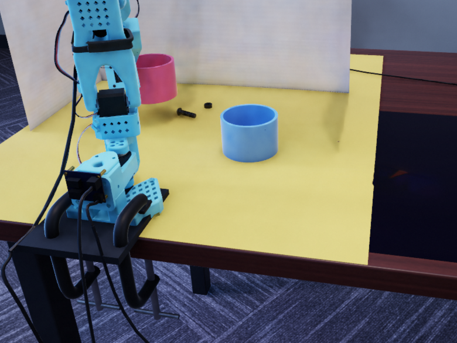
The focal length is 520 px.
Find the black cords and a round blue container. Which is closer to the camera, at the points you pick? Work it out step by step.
Black cords: at (120, 306), depth ≈ 55.3 cm
Round blue container: at (260, 139), depth ≈ 70.6 cm
Comparison: 55.3 < 70.6
Answer: black cords
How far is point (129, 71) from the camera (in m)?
0.59
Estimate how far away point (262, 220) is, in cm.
59.9
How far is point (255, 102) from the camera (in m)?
0.91
